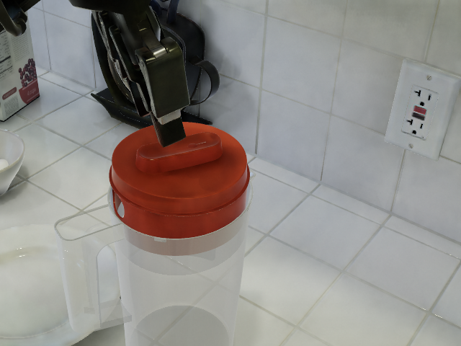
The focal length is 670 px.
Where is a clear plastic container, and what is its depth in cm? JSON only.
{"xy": [189, 287], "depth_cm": 59.0}
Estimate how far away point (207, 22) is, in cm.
95.8
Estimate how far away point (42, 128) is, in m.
1.062
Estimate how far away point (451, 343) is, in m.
0.739
